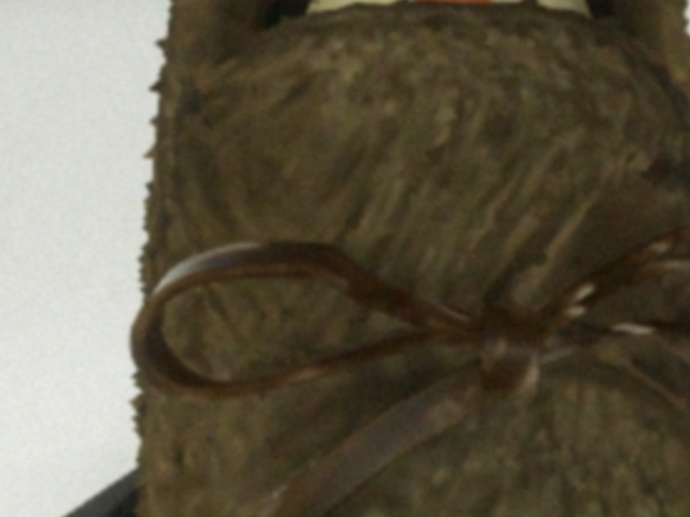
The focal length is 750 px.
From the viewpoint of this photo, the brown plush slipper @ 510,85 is 6.7 cm away.
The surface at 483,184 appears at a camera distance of 6.9 cm.
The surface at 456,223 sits 7.2 cm from the camera.
